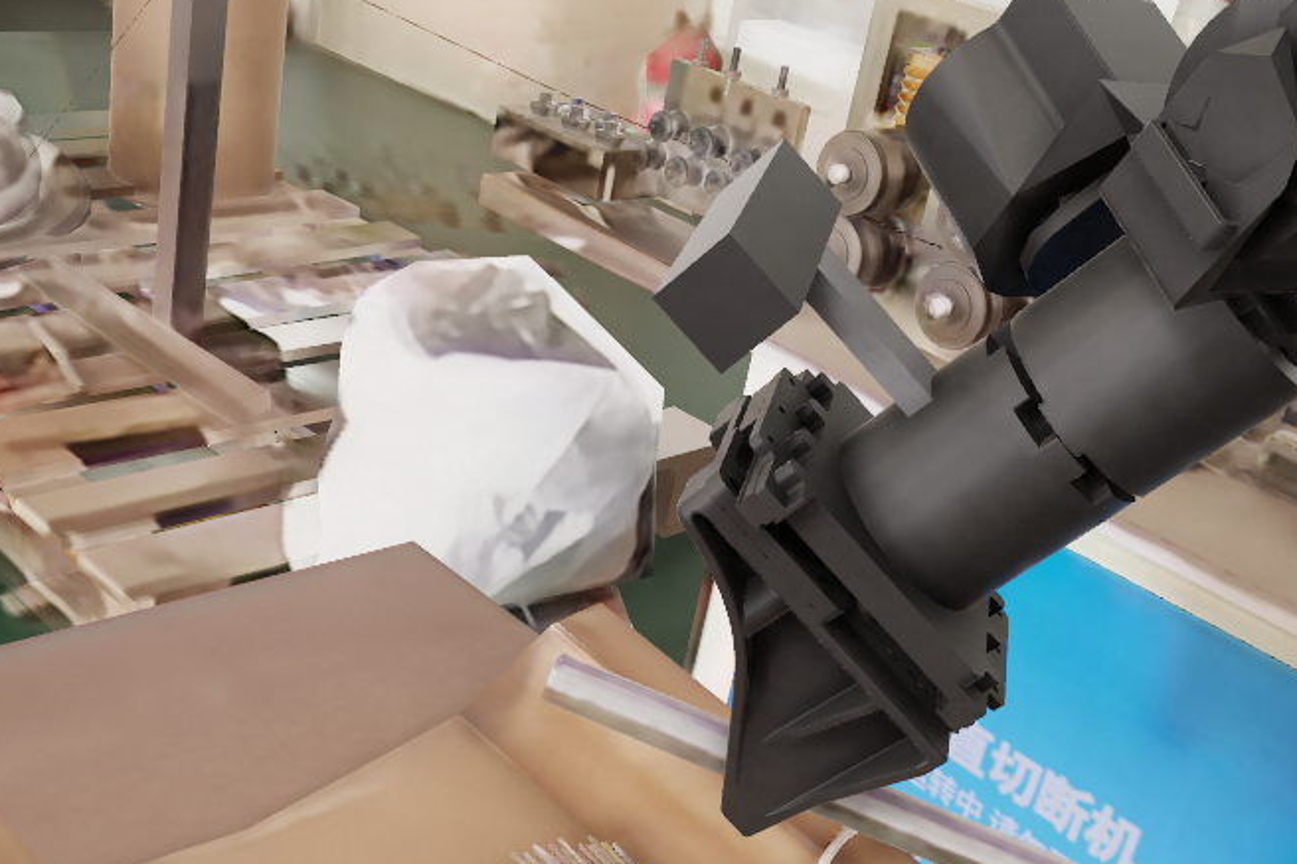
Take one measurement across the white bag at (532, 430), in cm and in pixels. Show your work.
True size ≈ 34.0 cm
Endpoints: (332, 419), (658, 438)
Apparent size = √((658 - 332)² + (438 - 419)²) = 327 px
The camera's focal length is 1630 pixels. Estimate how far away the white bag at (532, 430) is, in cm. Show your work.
Depth = focal length · true size / apparent size = 1630 · 34.0 / 327 = 169.5 cm
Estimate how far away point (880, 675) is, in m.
0.435
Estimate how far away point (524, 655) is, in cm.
63.3
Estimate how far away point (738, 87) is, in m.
1.364
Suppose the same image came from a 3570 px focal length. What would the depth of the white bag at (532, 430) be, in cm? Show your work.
Depth = focal length · true size / apparent size = 3570 · 34.0 / 327 = 371.2 cm
